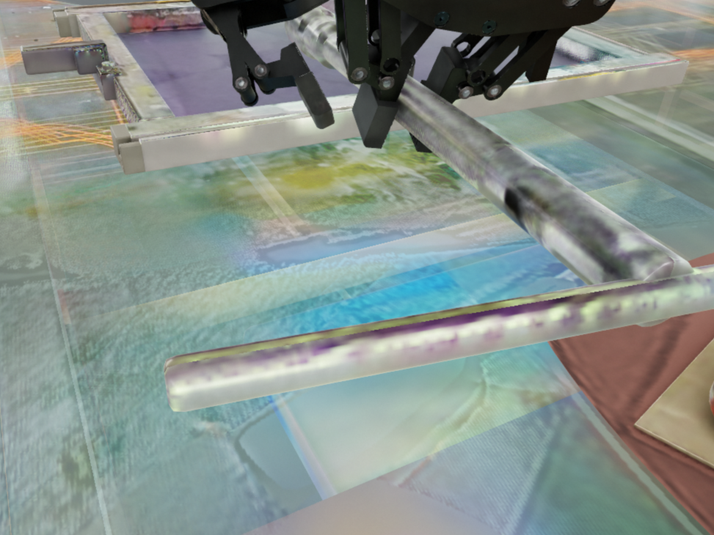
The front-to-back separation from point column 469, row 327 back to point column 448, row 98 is 113 mm.
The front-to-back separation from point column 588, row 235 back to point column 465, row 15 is 55 mm.
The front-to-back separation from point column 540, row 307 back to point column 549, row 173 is 42 mm.
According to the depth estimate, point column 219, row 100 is 570 mm from the camera.
